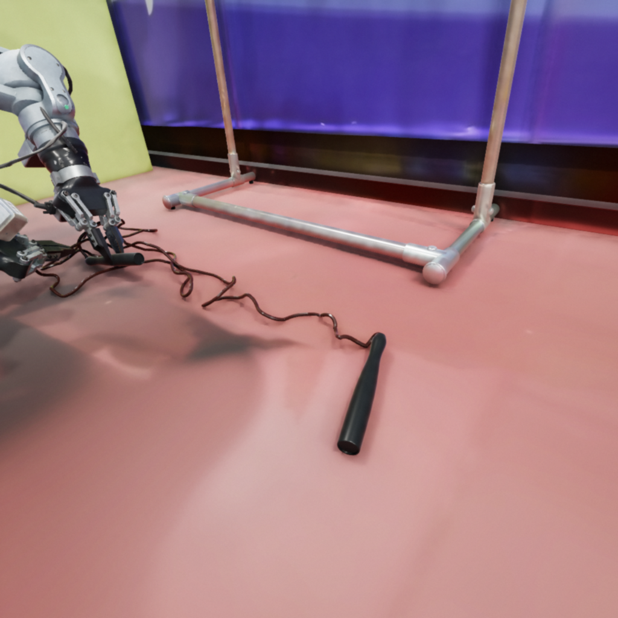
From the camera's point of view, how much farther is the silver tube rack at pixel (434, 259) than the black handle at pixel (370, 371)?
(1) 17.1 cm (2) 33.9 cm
1
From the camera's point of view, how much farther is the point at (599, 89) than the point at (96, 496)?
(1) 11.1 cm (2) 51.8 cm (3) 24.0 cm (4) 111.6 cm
3
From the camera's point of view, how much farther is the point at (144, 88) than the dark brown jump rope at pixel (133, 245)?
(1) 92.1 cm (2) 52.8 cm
2
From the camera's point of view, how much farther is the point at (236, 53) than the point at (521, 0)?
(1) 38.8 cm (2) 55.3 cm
1
